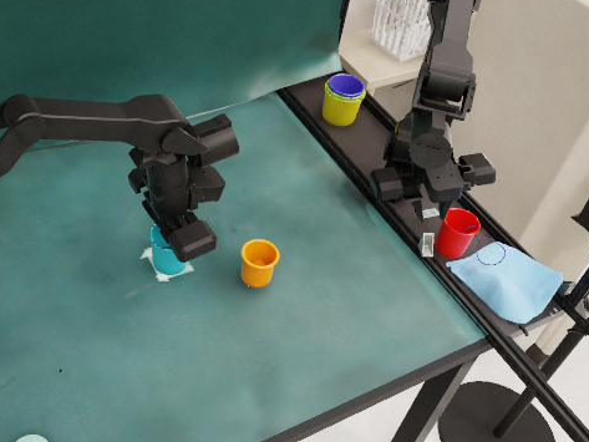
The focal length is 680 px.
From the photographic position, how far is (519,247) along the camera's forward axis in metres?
1.238

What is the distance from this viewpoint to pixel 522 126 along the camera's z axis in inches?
59.89

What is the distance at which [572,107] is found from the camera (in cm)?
140.2

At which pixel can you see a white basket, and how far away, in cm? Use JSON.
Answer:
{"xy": [389, 41], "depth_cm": 164.5}

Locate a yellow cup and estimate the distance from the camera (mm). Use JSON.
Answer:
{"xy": [335, 107], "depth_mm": 1394}

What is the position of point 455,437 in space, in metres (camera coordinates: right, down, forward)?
(0.400, 0.543, 1.793)

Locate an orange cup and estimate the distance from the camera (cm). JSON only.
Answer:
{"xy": [260, 248], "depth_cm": 109.7}

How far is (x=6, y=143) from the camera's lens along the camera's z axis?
730 mm

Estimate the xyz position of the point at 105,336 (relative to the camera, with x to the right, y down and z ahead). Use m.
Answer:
(-0.278, 0.170, 0.993)

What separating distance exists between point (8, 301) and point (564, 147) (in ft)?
3.641

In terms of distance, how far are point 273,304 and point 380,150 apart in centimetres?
46.3

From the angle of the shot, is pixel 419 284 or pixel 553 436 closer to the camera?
pixel 419 284

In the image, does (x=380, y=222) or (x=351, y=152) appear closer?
(x=380, y=222)

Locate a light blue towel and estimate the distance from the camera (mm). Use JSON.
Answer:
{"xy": [532, 283], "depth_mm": 1195}

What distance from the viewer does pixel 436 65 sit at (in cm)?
98.7

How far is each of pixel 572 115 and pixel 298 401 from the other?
2.744ft

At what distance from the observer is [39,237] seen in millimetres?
1096

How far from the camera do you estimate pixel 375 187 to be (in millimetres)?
1087

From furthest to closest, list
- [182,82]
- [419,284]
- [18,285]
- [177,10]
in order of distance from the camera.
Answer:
1. [182,82]
2. [177,10]
3. [419,284]
4. [18,285]

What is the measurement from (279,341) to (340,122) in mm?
553

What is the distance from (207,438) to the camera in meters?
0.916

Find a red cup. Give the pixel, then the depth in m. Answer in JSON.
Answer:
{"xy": [452, 232], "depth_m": 1.171}
